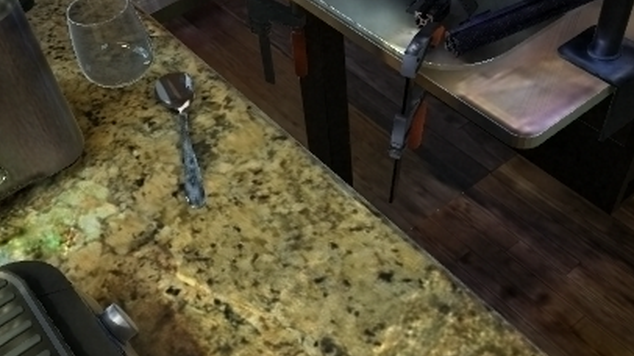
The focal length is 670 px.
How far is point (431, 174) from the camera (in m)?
1.857
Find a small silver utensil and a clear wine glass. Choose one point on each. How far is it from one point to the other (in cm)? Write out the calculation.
Small silver utensil: at (177, 89), depth ≈ 74.5 cm
Clear wine glass: at (128, 55), depth ≈ 72.0 cm
Gap across the image ≈ 5.7 cm
Depth gap = 74.5 - 72.0 = 2.5 cm
Straight-line distance = √(gap across the image² + depth gap²) = √(5.7² + 2.5²) = 6.2 cm
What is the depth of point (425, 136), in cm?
195.3
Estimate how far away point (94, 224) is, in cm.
63.4
